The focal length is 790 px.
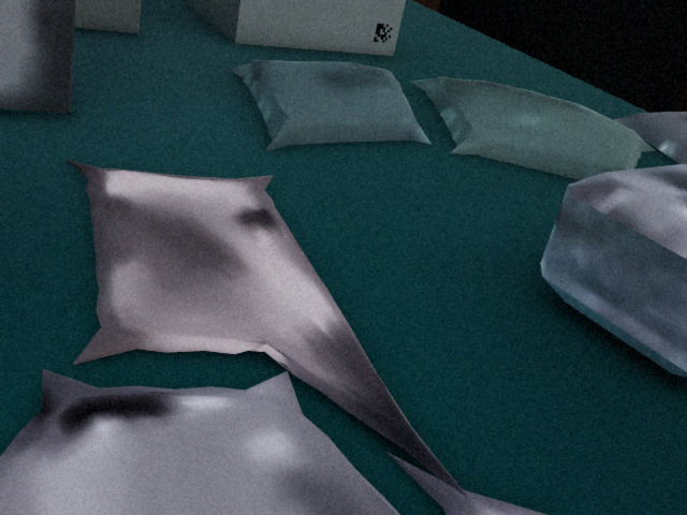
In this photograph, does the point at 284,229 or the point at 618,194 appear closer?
the point at 618,194

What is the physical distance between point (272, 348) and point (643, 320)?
0.157 m

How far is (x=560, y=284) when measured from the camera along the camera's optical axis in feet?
1.191

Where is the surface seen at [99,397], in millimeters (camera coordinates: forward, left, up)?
(243, 75, -43)

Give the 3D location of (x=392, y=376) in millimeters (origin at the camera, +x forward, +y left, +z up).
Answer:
(295, -18, -44)

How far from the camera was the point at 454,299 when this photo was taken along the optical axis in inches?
14.04

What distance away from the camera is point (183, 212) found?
363 millimetres

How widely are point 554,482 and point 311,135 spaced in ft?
0.977

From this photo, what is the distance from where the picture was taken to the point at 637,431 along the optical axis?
0.294 metres

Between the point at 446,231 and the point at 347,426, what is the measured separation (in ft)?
0.596

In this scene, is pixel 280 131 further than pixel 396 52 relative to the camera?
No

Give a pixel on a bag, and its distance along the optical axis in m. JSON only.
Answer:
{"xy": [295, 90], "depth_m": 0.528}

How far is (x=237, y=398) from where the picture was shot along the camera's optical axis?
257mm

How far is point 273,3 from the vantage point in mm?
689

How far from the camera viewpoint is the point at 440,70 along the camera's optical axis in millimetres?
757

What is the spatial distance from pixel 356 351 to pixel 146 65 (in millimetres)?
370

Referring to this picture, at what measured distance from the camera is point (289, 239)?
1.188 ft

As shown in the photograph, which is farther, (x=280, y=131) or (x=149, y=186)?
(x=280, y=131)
